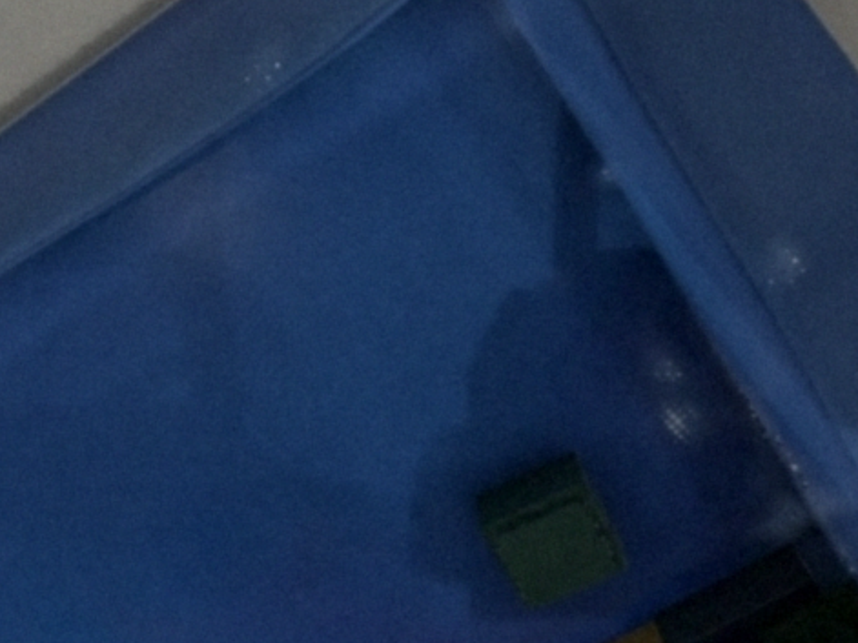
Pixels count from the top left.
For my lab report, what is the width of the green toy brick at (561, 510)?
Something like 1.7 cm.

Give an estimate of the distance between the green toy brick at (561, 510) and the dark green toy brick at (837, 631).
4.2 cm

